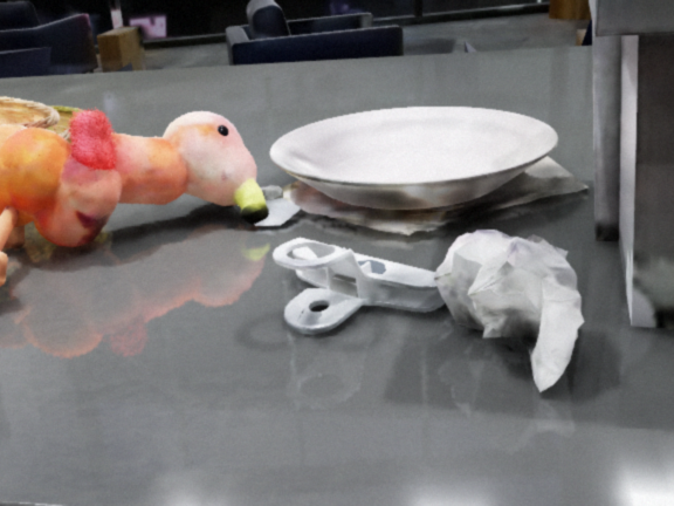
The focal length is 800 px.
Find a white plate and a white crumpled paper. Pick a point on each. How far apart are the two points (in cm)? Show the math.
White plate: at (404, 163), depth ≈ 64.1 cm
White crumpled paper: at (544, 285), depth ≈ 35.1 cm
Difference across the image ≈ 8.7 cm
Depth difference = 64.1 − 35.1 = 29.0 cm
Distance = √(difference across the image² + depth difference²) = √(8.7² + 29.0²) = 30.3 cm
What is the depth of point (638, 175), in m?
0.354
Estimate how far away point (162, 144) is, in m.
0.552
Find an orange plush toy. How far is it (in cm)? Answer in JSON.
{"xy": [38, 182], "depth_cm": 51.1}
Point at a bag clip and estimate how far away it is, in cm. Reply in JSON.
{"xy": [339, 272], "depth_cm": 43.4}
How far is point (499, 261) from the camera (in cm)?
36.1
